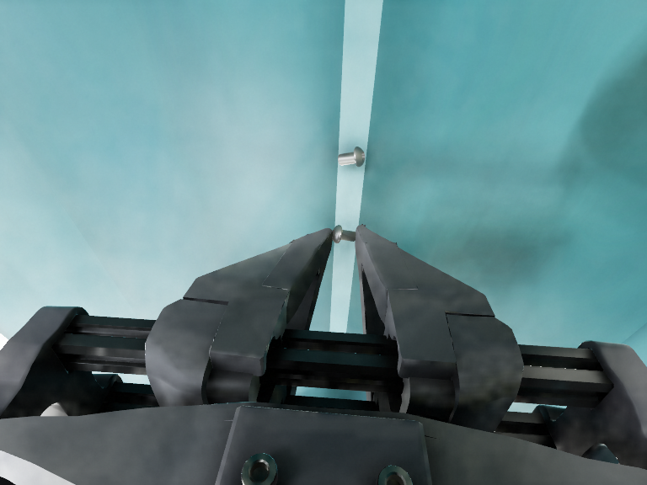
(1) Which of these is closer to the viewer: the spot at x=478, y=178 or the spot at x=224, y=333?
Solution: spot at x=224, y=333
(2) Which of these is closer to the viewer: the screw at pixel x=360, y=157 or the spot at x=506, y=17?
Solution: spot at x=506, y=17
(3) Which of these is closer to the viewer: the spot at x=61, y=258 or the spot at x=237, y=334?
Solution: spot at x=237, y=334
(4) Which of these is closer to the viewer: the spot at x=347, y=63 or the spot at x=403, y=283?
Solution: spot at x=403, y=283
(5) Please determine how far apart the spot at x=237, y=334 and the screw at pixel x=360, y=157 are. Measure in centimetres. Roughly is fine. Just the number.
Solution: 9
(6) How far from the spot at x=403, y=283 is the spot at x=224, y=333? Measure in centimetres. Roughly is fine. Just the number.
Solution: 5
